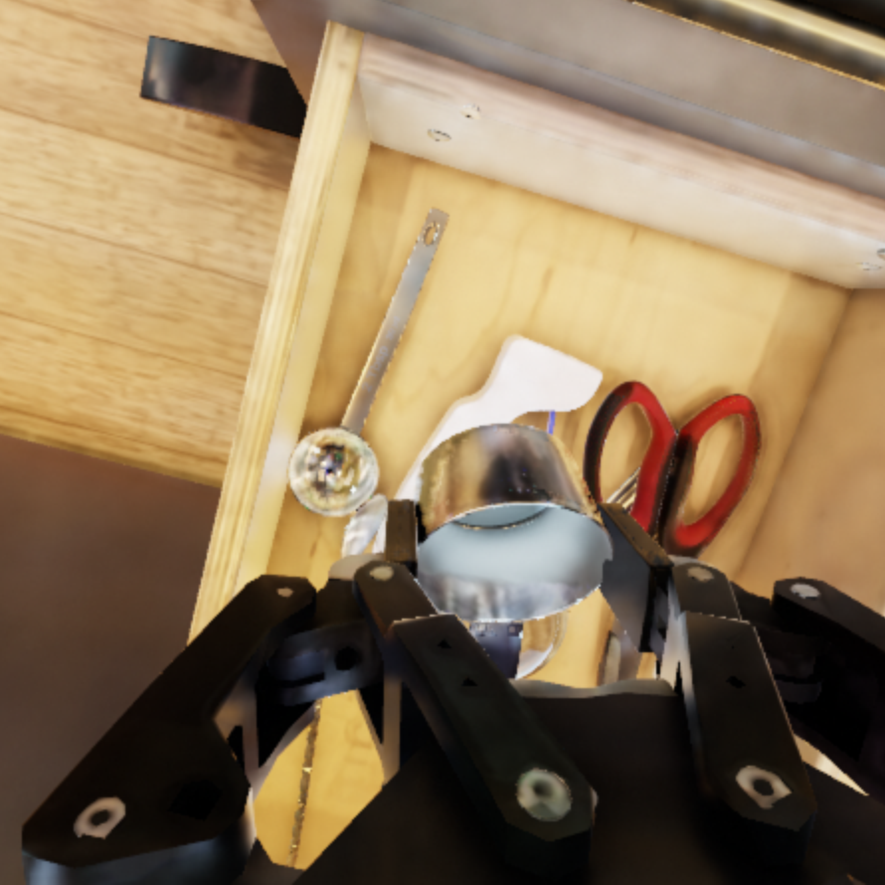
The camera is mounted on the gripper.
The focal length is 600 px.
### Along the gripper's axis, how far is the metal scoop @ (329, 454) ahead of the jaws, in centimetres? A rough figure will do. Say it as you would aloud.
thirteen centimetres

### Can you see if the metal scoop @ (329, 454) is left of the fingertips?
yes

